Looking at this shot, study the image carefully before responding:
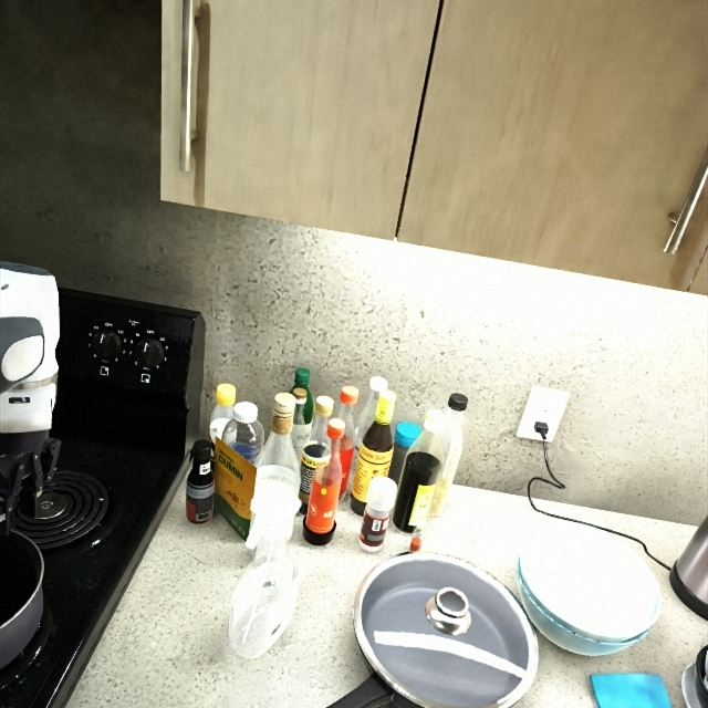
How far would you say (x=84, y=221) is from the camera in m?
1.07

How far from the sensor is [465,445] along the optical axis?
1223 mm

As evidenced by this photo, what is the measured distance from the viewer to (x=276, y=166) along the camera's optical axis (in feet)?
2.33

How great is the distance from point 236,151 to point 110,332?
468 millimetres

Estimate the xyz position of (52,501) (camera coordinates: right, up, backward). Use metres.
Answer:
(-0.495, -0.243, -0.967)

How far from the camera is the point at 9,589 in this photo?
808mm

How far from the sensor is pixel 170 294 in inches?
44.06

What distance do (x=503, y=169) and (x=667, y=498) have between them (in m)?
0.90

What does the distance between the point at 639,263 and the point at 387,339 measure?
0.50 m

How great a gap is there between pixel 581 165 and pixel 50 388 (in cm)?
68.5

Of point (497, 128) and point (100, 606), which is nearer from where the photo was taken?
point (497, 128)

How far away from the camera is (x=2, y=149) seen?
1020 millimetres

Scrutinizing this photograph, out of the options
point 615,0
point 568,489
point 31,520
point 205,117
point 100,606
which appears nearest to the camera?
point 615,0

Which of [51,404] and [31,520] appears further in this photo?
[31,520]

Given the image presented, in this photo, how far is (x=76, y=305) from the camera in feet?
3.35

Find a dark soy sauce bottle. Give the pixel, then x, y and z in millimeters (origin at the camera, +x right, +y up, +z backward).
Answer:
(417, 490), at (115, -246, -1060)

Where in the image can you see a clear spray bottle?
[259, 627]

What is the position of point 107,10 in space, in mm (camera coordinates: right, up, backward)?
(-381, 532, -912)

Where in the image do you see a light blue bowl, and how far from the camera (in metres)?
(610, 607), 0.992 metres

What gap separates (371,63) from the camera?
654 mm
